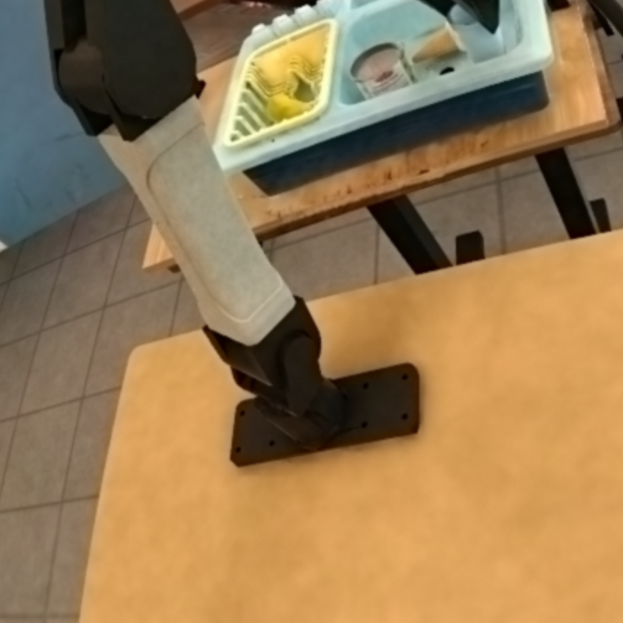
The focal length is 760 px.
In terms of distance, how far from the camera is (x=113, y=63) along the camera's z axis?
43.3 centimetres

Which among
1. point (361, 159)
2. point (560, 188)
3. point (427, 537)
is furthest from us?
point (560, 188)

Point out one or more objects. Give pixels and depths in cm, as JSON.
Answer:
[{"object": "yellow dish rack", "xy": [295, 56], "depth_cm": 90.2}]

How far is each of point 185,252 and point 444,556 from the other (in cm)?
31.0

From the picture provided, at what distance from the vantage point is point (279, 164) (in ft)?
2.783

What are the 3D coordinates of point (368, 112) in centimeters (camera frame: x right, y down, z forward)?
(5.4, -20.1, 75.4)

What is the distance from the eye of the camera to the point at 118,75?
17.21 inches

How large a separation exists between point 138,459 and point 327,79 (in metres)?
0.463

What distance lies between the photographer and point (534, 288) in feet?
2.208

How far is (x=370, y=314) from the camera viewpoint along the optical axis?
76.0 centimetres

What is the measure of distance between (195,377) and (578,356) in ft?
1.398

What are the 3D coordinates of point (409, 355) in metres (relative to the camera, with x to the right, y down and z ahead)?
(0.092, 0.041, 0.707)

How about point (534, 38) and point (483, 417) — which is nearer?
point (483, 417)

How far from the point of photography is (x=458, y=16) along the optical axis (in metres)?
0.729

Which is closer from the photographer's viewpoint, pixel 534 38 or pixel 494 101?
pixel 534 38

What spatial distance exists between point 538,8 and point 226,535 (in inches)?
24.01

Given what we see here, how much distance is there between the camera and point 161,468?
0.802m

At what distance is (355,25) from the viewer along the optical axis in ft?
2.880
